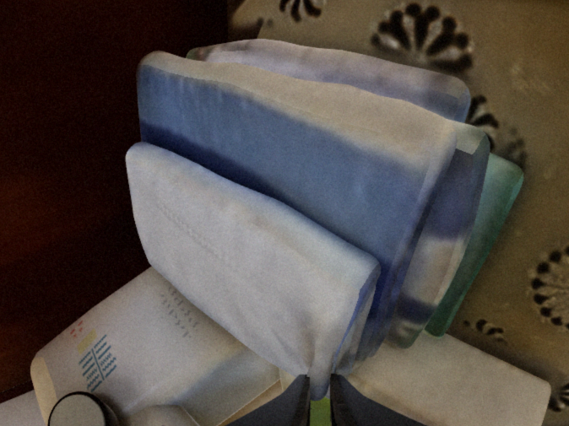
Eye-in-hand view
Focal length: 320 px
Before approaching the blue striped towel seen at [300, 148], the arm must first move 0.008 meters left and 0.108 meters up.
Counting only the direction the gripper points, the blue striped towel seen at [300, 148] is ahead of the jaw tips by 0.015 meters.
